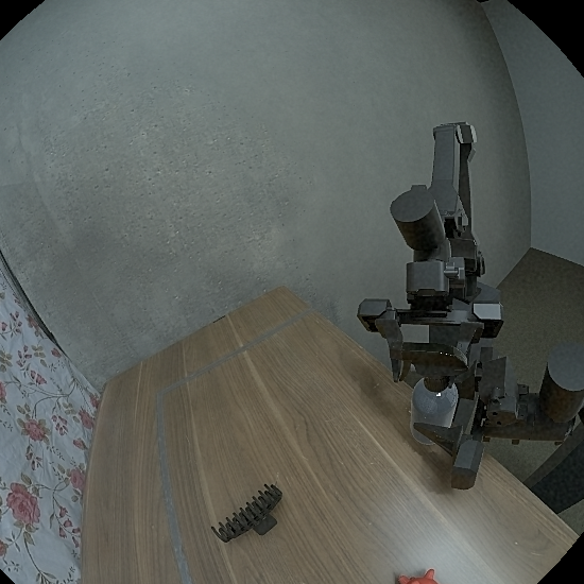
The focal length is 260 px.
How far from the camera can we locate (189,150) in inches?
25.71

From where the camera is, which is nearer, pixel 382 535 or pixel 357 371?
pixel 382 535

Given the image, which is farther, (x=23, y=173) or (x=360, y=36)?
(x=360, y=36)

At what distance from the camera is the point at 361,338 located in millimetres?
1163

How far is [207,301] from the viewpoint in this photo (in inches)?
32.39

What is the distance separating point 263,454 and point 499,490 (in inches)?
14.68

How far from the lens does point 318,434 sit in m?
0.388

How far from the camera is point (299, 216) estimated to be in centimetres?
86.1

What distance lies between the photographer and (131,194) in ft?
2.047

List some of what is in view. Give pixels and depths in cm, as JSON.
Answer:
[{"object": "black hair clip", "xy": [263, 524], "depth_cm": 26.5}]

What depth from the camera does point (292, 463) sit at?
35.4cm

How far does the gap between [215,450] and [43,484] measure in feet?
1.365

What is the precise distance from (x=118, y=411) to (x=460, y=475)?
0.789 meters

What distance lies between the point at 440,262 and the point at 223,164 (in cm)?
68.3

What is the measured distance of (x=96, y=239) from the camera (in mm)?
615

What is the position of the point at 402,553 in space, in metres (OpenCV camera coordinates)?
(0.142, 0.311, 0.184)

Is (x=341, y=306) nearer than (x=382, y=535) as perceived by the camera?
No

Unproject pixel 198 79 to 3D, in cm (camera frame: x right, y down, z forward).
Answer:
(-26.9, -65.1, 58.0)
